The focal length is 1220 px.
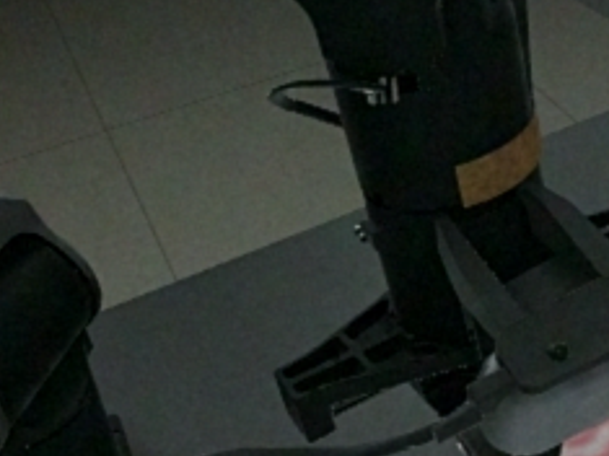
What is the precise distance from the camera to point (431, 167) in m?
0.35

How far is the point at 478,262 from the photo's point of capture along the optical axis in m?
0.34

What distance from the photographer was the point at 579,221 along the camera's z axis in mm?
347

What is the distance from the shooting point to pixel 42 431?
1.762 ft

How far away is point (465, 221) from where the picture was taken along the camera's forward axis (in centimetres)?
36.0

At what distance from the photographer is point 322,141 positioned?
2372 millimetres

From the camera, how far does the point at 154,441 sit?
0.67 metres

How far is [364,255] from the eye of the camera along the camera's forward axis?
0.77m

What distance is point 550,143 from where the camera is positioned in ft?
2.75
